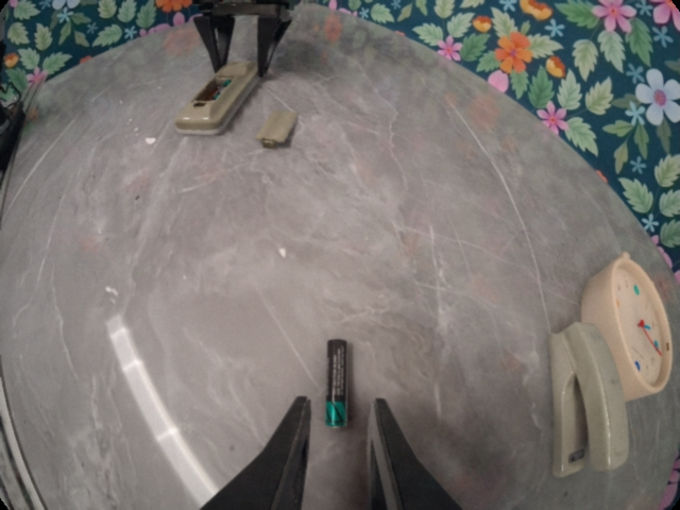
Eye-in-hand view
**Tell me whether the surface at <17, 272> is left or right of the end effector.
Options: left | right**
left

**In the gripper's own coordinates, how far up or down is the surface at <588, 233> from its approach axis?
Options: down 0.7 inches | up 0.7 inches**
up 0.7 inches

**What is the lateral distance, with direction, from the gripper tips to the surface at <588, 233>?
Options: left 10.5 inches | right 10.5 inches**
right 10.5 inches

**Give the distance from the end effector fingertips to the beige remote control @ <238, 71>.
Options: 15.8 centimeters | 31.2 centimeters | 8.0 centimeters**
31.2 centimeters

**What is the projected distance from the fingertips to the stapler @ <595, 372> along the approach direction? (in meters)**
0.016 meters

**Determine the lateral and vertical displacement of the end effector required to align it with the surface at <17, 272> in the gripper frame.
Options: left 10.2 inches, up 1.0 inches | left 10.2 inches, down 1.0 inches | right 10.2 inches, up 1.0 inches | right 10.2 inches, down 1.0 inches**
left 10.2 inches, up 1.0 inches

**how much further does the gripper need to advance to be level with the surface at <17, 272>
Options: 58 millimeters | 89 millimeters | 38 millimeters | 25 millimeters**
38 millimeters

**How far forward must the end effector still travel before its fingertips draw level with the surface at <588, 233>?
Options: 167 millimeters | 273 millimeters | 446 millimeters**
167 millimeters

